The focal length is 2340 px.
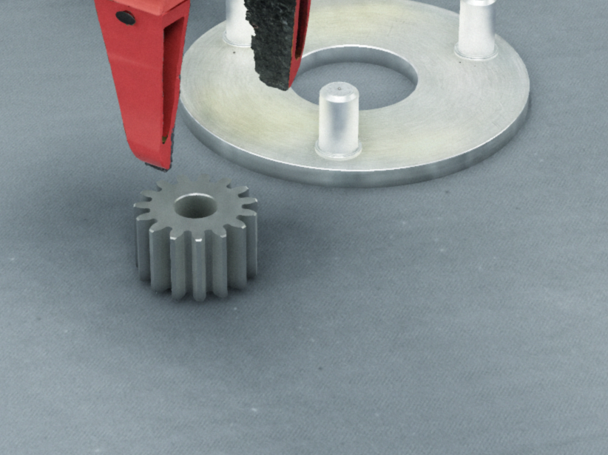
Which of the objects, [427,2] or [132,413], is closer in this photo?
[132,413]

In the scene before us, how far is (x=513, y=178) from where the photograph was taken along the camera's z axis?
0.86 meters

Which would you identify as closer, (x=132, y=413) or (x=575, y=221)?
(x=132, y=413)

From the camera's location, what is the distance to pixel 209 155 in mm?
877

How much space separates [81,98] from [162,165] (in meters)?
0.18

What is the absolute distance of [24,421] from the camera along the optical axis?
743 mm

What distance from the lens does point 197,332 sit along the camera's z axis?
78.3 centimetres

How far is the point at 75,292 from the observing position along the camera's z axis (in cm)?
80.2

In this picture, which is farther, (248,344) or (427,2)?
(427,2)

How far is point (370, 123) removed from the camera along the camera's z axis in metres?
0.88

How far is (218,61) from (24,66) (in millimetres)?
79

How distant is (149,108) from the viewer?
0.72 metres

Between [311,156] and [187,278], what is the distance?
3.47 inches

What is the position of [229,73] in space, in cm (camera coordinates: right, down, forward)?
(-2.9, -6.0, 91.2)

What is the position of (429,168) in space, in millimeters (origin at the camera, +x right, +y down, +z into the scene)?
(46, -22, 859)

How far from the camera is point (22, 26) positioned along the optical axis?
3.149 feet

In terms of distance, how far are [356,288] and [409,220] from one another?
0.154ft

